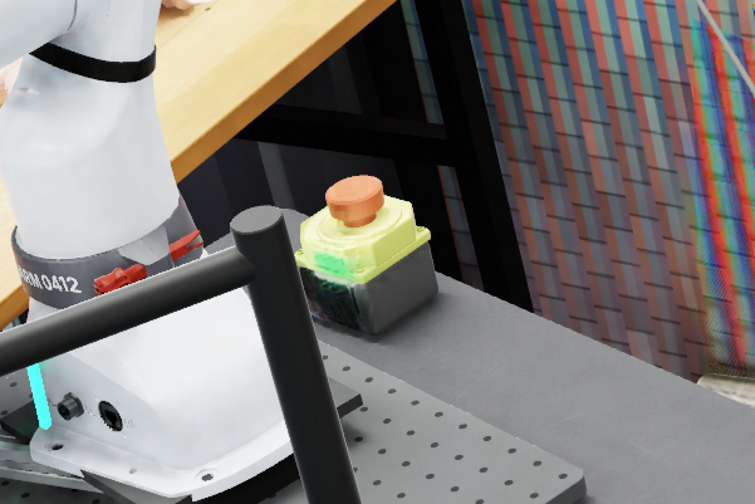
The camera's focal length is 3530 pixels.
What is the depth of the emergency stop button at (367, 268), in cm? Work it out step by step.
Real span ≈ 9.8 cm
Edges: (325, 207), (401, 317)
Span in the image = √((401 - 325)² + (317 - 207)²) = 134 px
Distance = focal length × real span / span in the image = 3530 × 9.8 / 134 = 258.2 cm
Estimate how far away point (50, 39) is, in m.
2.265
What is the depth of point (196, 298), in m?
2.026
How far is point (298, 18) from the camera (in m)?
3.041
